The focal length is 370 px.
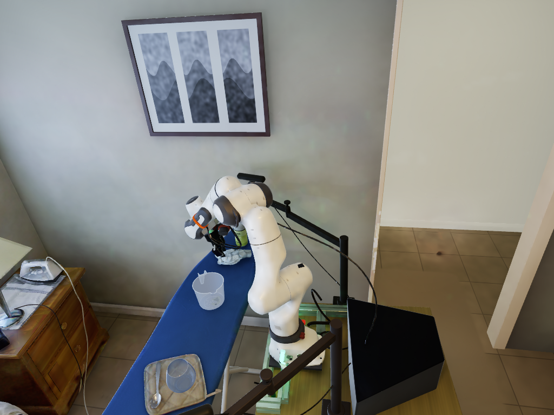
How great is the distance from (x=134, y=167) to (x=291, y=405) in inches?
58.75

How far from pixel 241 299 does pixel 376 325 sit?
1.917ft

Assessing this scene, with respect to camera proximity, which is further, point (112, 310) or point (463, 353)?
point (112, 310)

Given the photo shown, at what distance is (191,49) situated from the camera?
1.68 m

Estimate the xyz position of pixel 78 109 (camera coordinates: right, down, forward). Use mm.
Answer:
(-1055, -522, 1951)

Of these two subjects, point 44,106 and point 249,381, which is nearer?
point 44,106

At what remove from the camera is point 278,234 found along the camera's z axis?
1.22 m

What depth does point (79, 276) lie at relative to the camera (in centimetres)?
224.8

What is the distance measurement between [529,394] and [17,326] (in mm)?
2838

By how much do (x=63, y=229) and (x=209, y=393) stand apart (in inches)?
68.62

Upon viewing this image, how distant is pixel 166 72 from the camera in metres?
1.75

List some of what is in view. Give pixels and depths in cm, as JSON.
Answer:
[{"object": "clear plastic measuring jug", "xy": [205, 282], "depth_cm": 163.3}, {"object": "clear stemless wine glass", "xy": [182, 379], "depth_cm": 123.0}, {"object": "crumpled grey cloth", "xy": [237, 254], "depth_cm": 179.8}, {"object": "iron", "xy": [50, 267], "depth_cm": 214.6}, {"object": "nightstand drawer", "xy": [39, 348], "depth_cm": 196.0}]

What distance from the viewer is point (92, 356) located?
7.881ft

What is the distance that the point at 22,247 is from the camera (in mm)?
1876

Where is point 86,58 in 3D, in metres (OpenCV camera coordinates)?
(-0.931, -0.730, 1.796)

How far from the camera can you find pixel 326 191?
196.2 centimetres

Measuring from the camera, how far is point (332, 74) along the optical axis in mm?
1646

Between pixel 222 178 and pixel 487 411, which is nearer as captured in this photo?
pixel 222 178
